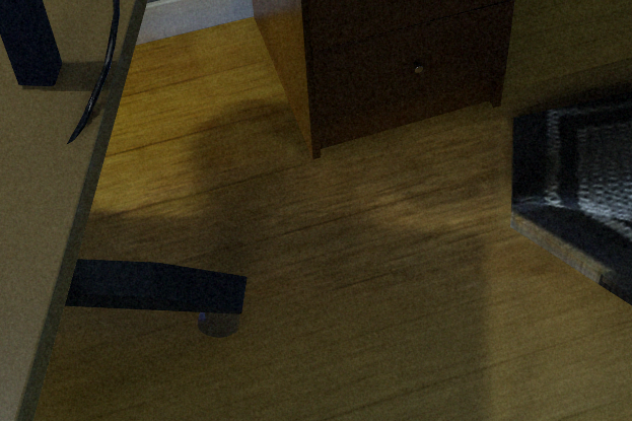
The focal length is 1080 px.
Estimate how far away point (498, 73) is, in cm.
190.8
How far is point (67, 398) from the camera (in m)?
1.64
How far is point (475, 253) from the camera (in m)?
1.79
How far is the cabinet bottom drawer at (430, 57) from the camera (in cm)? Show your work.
Physical size ≈ 35.3 cm
Endpoints: (313, 87), (510, 37)
Size in the image = √((510 - 313)² + (87 - 37)²) = 203 px
Depth = focal length · physical size / size in the image = 1080 · 35.3 / 203 = 187.8 cm
